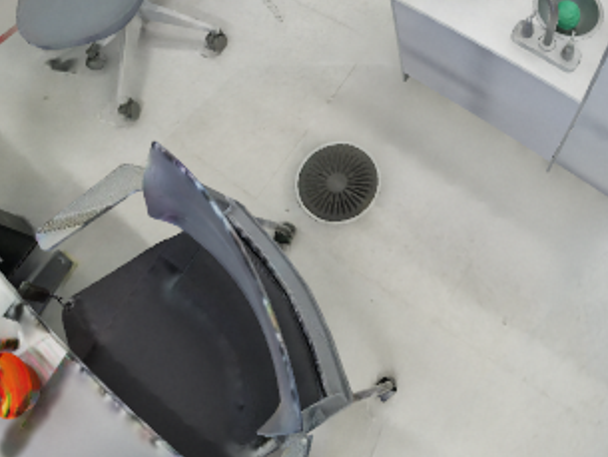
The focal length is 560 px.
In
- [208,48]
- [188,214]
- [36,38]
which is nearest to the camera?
[188,214]

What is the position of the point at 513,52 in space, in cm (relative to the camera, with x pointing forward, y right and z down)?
(107.4, 44.0, -35.6)

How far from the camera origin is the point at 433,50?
129.4cm

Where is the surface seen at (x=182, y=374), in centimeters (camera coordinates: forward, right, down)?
(104.7, -23.1, 28.5)

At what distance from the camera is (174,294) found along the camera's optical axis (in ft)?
3.572

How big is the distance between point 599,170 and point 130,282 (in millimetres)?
1108

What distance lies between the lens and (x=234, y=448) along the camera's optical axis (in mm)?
997

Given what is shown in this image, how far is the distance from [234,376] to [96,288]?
35.3 centimetres

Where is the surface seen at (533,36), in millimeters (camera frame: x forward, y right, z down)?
(1054, 482, -387)

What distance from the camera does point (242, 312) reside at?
105.4 cm

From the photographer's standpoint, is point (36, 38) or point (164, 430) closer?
point (164, 430)

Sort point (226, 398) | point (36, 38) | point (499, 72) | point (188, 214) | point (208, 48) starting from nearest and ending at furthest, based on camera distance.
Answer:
point (188, 214) < point (226, 398) < point (499, 72) < point (36, 38) < point (208, 48)

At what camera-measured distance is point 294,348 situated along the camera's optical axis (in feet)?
3.344

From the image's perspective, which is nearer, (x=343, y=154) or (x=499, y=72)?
(x=499, y=72)

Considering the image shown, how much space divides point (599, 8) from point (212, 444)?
119.9cm

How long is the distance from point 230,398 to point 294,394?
1.233 ft

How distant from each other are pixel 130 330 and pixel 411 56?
96.8 centimetres

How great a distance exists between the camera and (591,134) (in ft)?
3.692

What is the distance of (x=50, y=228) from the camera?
989 millimetres

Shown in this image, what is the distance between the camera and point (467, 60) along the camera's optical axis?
1.222 meters

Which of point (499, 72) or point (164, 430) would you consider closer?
point (164, 430)

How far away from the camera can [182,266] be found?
43.29 inches

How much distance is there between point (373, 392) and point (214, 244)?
50.2 cm
